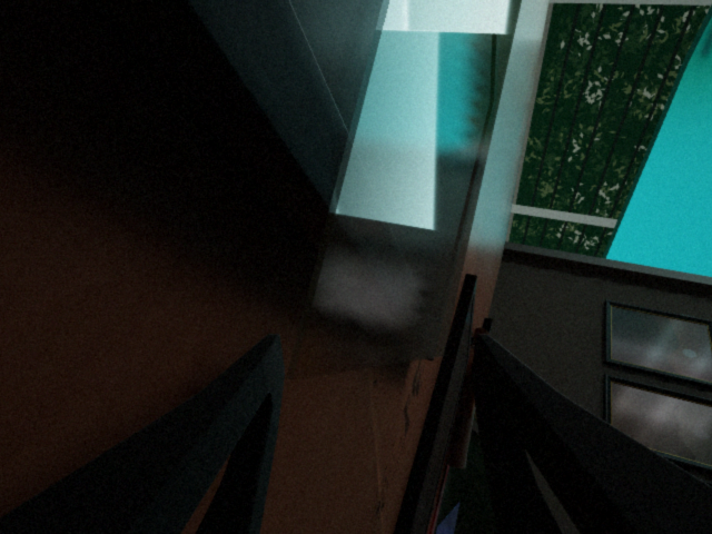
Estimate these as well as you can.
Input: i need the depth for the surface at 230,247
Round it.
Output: Seen from the camera, the surface at 230,247 lies at a depth of 10 cm.
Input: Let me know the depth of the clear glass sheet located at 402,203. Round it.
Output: From where the picture was taken, the clear glass sheet located at 402,203 is about 16 cm away.
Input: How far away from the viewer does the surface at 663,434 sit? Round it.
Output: The camera sees the surface at 663,434 at a depth of 162 cm.
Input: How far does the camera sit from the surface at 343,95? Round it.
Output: The surface at 343,95 lies at roughly 11 cm from the camera.
